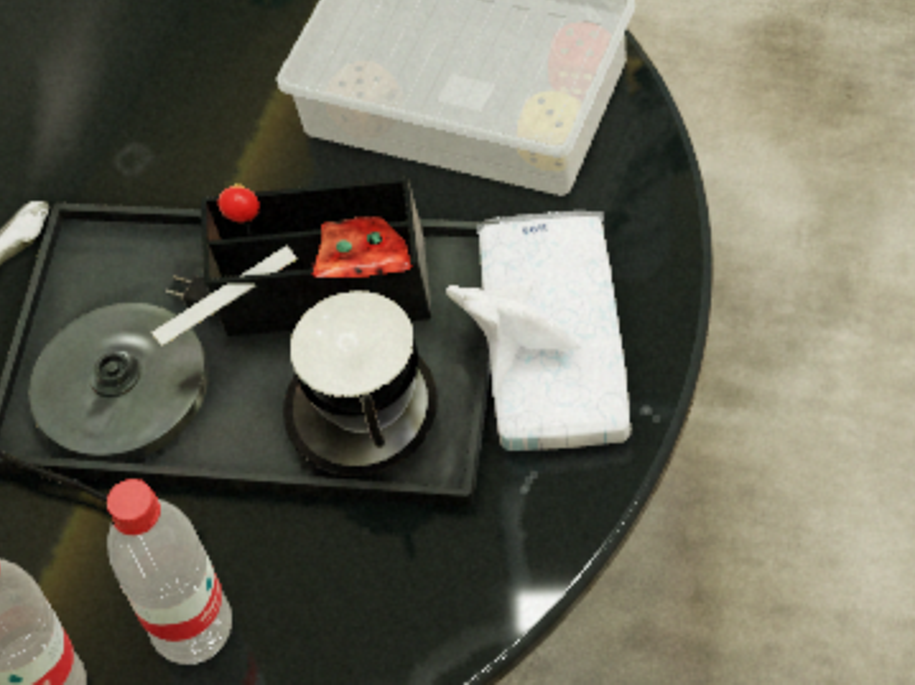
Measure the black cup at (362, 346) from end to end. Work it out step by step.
Actual span ≈ 9.8 cm
Opposite edges: (322, 414), (390, 300)
Apparent span = sqrt((390 - 322)^2 + (414 - 300)^2) = 133 px
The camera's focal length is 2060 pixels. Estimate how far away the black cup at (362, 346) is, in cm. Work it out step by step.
Depth = focal length * actual span / apparent span = 2060 * 9.8 / 133 = 151.8 cm
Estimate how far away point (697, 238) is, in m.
1.668
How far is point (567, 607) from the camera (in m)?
1.482
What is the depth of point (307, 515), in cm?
155.4
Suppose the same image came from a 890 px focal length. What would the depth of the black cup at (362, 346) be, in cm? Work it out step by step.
Depth = focal length * actual span / apparent span = 890 * 9.8 / 133 = 65.6 cm
